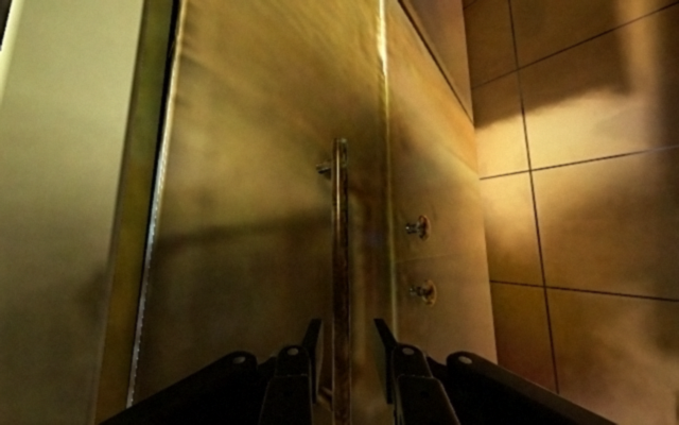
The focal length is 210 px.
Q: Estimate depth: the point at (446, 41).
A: 524 mm
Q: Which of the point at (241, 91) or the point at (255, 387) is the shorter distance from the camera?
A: the point at (255, 387)
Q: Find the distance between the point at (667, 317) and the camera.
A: 492 mm
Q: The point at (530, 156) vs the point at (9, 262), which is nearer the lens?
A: the point at (9, 262)
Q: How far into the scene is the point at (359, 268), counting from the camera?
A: 196 mm
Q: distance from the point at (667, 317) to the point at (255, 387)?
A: 911 mm
